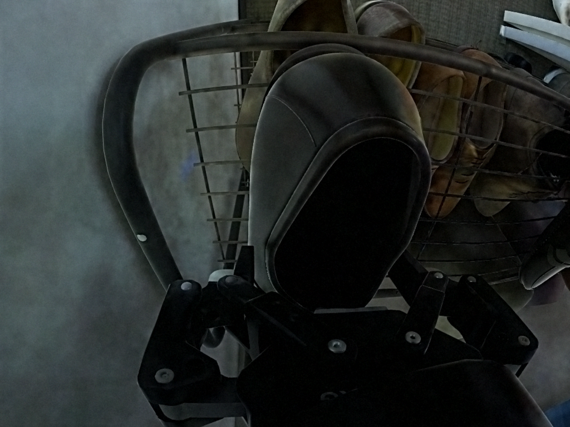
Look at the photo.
Which way, up or down in its own camera frame, should the end effector shift to point directly at the dark shoe seen at x=314, y=207?
up
Sideways distance, fingertips to point x=203, y=20 (m)?
left 0.112 m
left shift needed to align gripper with point x=186, y=180? (Y/N)
Y
Along the gripper's forward direction, how far do the fingertips have left to the dark shoe seen at x=314, y=207 (m)?
0.018 m
From the end effector's own viewpoint, up or down to point at point x=203, y=20?
up
Quick one: in the hand's frame, is point x=186, y=180 up or down from the tool line, and how far (m)?
up 0.034 m
Looking at this frame, how far are the fingertips from point x=413, y=245 (m)?
0.446 m
Need the left-right offset of the dark shoe seen at x=314, y=207 wrt the fingertips. Measure in m.
left 0.004 m
